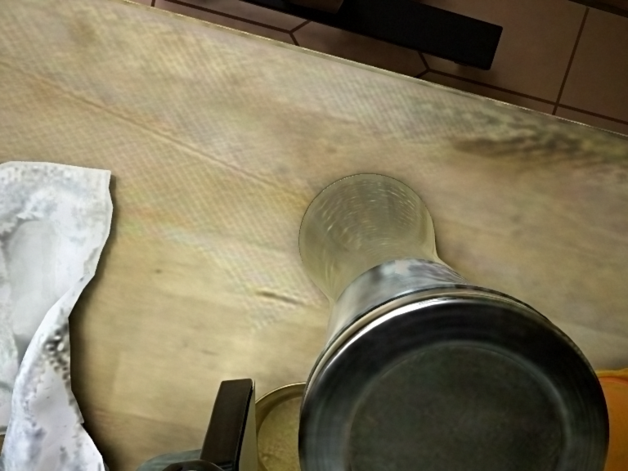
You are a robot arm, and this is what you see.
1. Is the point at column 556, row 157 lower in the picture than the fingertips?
Nope.
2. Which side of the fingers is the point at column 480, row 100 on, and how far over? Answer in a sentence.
I need to move sideways to line up with the point at column 480, row 100, and the move is 50 mm to the right.
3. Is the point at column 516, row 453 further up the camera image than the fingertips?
Nope.
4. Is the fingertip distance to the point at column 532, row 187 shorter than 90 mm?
Nope.
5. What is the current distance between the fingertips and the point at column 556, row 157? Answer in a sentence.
The separation between the fingertips and the point at column 556, row 157 measures 186 mm.
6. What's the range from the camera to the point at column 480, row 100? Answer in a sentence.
The camera sees the point at column 480, row 100 at a depth of 310 mm.
